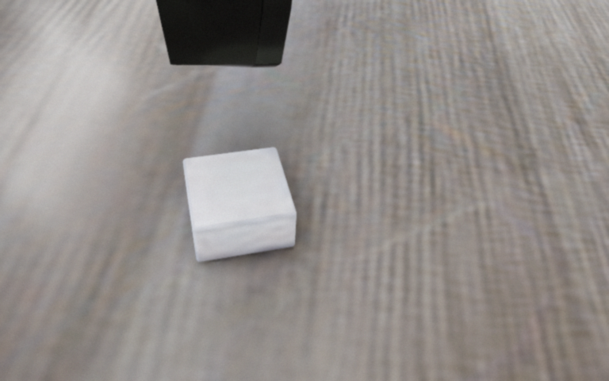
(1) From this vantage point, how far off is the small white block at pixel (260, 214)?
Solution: 16.6 centimetres
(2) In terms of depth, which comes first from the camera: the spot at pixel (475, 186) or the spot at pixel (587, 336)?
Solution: the spot at pixel (587, 336)
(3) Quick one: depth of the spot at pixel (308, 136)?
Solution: 21.6 centimetres
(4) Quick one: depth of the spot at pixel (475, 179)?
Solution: 20.3 centimetres
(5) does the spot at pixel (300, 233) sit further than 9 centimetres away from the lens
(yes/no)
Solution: yes
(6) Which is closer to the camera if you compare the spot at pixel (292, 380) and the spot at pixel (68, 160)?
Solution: the spot at pixel (292, 380)
